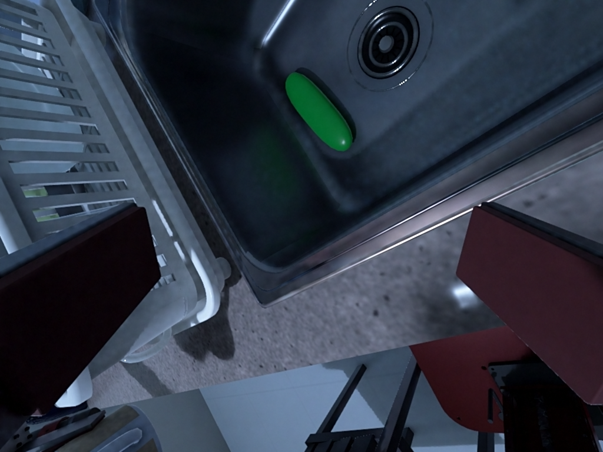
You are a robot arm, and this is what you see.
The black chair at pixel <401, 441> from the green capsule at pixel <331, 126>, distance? roughly 91.2 cm
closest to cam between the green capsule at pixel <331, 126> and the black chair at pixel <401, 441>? the green capsule
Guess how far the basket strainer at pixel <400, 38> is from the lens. roughly 34.3 cm
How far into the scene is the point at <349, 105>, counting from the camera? roughly 39.5 cm
